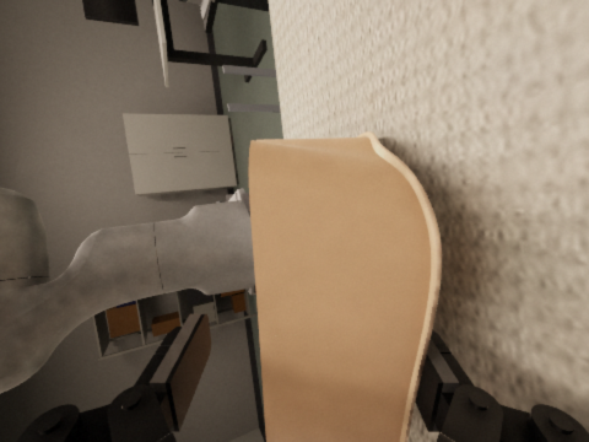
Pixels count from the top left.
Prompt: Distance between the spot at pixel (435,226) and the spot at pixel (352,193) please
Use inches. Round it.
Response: 1 in

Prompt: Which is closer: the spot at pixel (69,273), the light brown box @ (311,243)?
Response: the light brown box @ (311,243)

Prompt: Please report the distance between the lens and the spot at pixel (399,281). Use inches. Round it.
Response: 3 in

